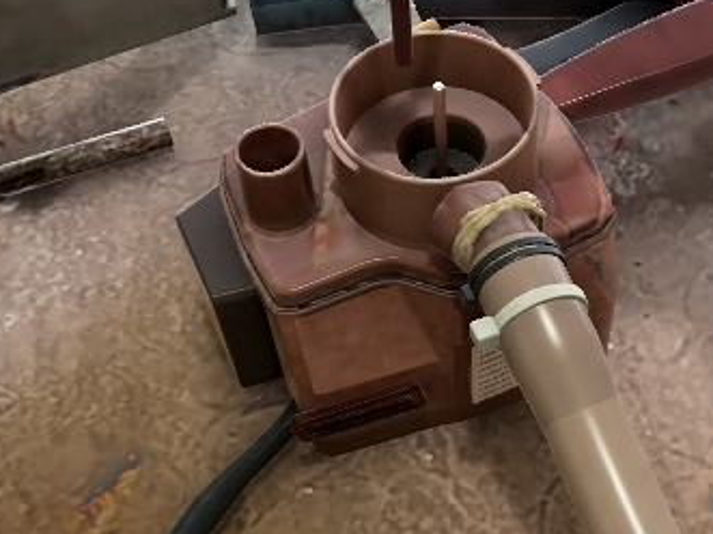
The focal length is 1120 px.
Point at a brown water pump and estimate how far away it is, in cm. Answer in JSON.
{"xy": [309, 212], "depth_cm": 24.1}
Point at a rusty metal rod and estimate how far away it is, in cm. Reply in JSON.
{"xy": [143, 141], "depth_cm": 31.8}
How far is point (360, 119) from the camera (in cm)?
25.1
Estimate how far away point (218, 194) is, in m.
0.26
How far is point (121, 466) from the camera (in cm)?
27.0
